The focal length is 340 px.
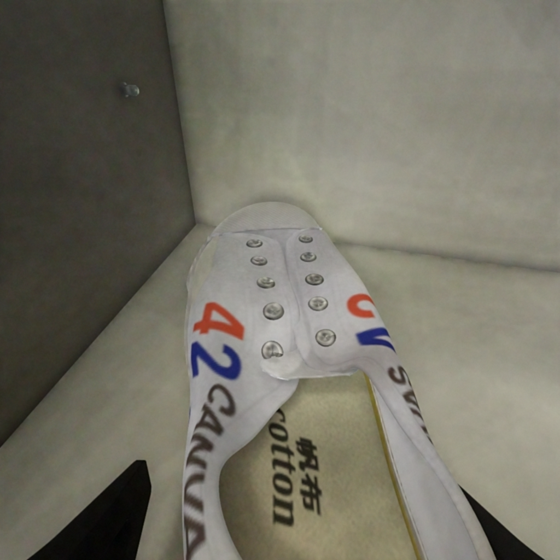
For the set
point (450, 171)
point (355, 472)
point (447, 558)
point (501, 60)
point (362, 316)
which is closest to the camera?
point (447, 558)

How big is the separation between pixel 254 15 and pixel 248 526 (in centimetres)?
24.8

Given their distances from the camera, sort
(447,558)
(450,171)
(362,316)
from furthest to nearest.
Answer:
1. (450,171)
2. (362,316)
3. (447,558)

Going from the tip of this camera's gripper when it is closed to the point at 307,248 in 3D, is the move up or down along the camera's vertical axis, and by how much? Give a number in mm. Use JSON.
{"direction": "up", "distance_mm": 79}

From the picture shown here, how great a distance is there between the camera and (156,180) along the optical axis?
0.747 feet

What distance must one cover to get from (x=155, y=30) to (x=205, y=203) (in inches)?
4.54

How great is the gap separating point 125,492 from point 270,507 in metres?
0.047

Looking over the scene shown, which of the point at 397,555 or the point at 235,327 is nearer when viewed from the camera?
the point at 397,555

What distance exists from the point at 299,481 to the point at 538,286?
21.0cm

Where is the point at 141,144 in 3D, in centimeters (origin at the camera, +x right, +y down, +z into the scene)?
(-8.3, -8.1, 20.6)

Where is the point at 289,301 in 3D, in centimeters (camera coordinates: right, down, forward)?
(0.4, 1.0, 15.8)

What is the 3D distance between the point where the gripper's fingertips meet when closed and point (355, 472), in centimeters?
3.1

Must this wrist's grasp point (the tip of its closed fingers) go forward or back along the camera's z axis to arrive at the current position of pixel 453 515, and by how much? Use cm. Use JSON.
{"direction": "back", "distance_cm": 2.8}

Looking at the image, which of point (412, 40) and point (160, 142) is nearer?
point (412, 40)

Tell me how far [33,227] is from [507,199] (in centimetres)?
26.6

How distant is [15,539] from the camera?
0.394ft

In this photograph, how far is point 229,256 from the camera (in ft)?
0.613

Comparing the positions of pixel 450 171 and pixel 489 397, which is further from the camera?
pixel 450 171

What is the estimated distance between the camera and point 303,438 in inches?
5.21

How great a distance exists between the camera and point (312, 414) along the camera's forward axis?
0.140 metres

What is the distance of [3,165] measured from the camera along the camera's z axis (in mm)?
129

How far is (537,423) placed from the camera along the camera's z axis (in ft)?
0.507

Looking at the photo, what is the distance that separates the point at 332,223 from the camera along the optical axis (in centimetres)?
26.3

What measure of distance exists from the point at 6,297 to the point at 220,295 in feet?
0.280

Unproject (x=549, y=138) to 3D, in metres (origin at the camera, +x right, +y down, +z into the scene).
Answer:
(0.157, -0.082, 0.200)

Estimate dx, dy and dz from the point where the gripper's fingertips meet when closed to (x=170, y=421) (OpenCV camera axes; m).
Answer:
(-0.050, 0.003, 0.046)

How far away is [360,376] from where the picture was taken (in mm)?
156
